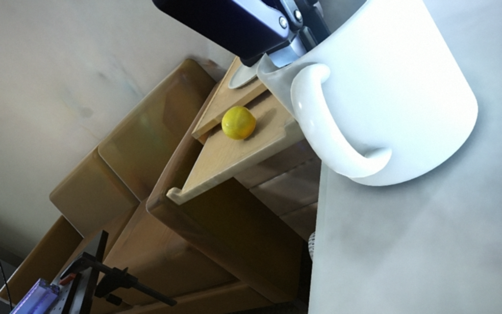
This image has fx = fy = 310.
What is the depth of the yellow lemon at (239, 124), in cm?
62.9
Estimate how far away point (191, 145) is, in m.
0.970
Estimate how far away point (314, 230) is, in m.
1.003
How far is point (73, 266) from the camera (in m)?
0.654
